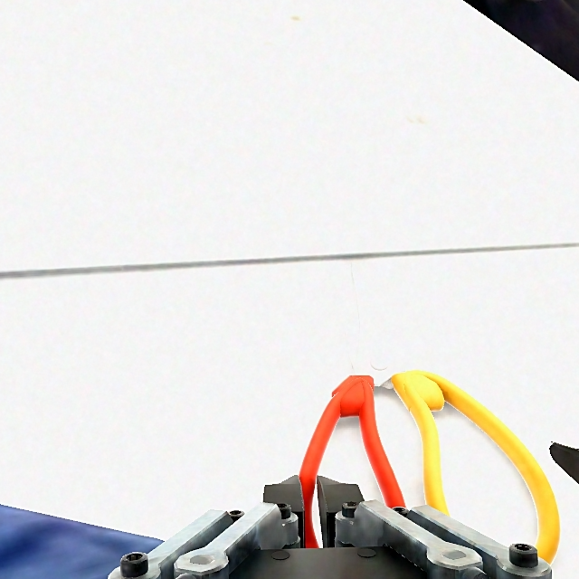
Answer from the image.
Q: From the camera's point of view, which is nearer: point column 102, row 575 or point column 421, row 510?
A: point column 421, row 510
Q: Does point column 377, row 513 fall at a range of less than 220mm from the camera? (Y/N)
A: Y
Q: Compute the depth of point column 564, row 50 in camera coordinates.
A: roughly 959mm
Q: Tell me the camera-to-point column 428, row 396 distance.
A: roughly 250mm
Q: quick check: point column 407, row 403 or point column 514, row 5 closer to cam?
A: point column 407, row 403
